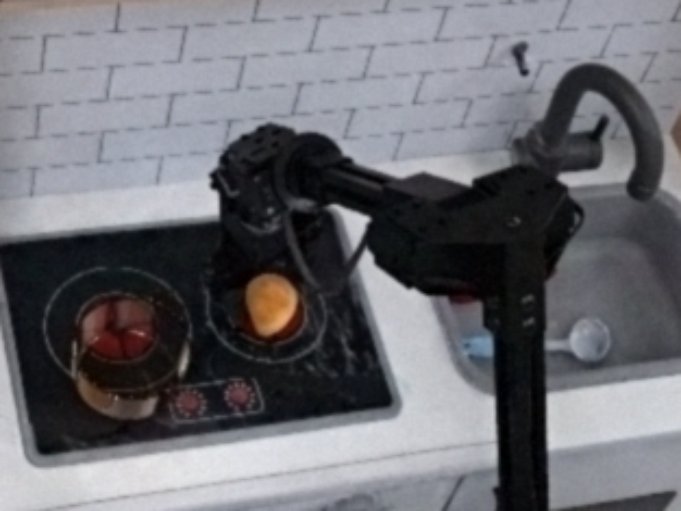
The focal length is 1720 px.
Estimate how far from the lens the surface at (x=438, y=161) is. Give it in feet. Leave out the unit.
4.6

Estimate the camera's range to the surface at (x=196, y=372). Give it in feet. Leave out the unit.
4.1

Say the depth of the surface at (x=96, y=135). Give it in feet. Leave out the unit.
4.2

